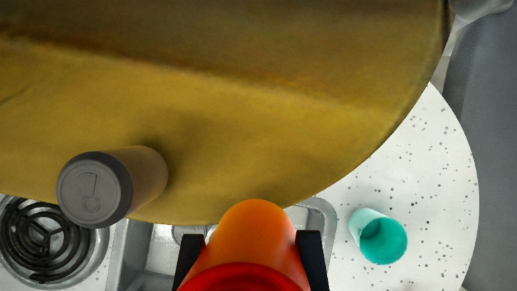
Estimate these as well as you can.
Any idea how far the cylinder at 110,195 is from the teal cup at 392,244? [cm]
My estimate is 33.4 centimetres.
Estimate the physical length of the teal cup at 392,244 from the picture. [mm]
It comes to about 67 millimetres.
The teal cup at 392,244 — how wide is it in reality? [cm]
About 4.7 centimetres, judging by the image.
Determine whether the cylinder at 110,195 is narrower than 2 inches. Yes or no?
Yes
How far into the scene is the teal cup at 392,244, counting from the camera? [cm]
Looks like 38.4 centimetres.
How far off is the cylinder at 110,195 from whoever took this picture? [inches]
Depth: 4.9 inches.
